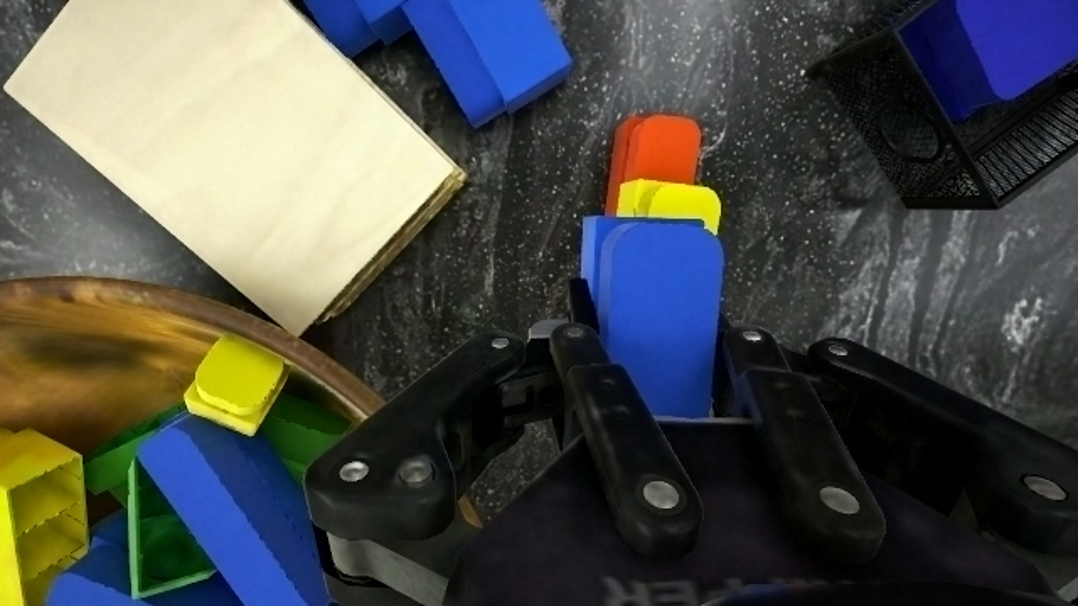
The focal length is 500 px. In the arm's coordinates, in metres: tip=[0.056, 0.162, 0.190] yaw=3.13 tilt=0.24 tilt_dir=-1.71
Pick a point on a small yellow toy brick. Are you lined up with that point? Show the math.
Small yellow toy brick: pixel (231, 367)
Where the gripper would land: (587, 263)
Error right in the image ≈ -0.158 m
Error up in the image ≈ -0.036 m
Image right, in the arm's axes = (cos(yaw), sin(yaw)) = (cos(3.13), sin(3.13)) = (-1.000, 0.012)
Image up, in the arm's axes = (-sin(yaw), cos(yaw)) = (-0.012, -1.000)
Move = error right · image right + error up · image up = -0.158 · (-1.000, 0.012) + (-0.036) · (-0.012, -1.000) = (0.158, 0.034) m
New position = tip + move = (0.056, 0.162) + (0.158, 0.034) = (0.214, 0.196) m
Length of the move = √(0.158² + 0.034²) = 0.162 m
Lined up (within 0.02 m)? 0.162 ≥ 0.02, so no
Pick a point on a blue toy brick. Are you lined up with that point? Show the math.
Blue toy brick: pixel (480, 39)
Where the gripper would land: (587, 263)
Error right in the image ≈ -0.059 m
Error up in the image ≈ 0.111 m
Image right, in the arm's axes = (cos(yaw), sin(yaw)) = (cos(3.13), sin(3.13)) = (-1.000, 0.012)
Image up, in the arm's axes = (-sin(yaw), cos(yaw)) = (-0.012, -1.000)
Move = error right · image right + error up · image up = -0.059 · (-1.000, 0.012) + 0.111 · (-0.012, -1.000) = (0.058, -0.112) m
New position = tip + move = (0.056, 0.162) + (0.058, -0.112) = (0.114, 0.050) m
Length of the move = √(0.058² + (-0.112)²) = 0.126 m
Lined up (within 0.02 m)? 0.126 ≥ 0.02, so no
